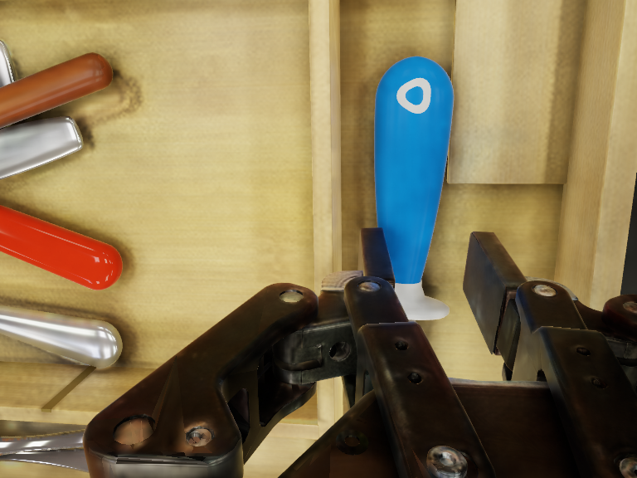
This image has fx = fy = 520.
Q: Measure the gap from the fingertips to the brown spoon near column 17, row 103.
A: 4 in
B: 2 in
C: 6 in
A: C
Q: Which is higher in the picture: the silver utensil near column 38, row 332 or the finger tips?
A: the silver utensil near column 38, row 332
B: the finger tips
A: B
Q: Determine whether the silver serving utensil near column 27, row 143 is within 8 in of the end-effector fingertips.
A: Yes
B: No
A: A
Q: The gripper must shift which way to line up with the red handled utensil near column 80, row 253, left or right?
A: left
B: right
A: A
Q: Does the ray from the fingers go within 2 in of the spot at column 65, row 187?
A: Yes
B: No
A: B
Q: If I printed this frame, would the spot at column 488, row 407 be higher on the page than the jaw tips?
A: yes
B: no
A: B
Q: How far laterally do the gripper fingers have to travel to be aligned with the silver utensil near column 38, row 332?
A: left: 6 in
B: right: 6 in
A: A
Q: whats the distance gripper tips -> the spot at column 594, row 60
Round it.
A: 3 in
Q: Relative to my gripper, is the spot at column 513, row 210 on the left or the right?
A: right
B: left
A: A
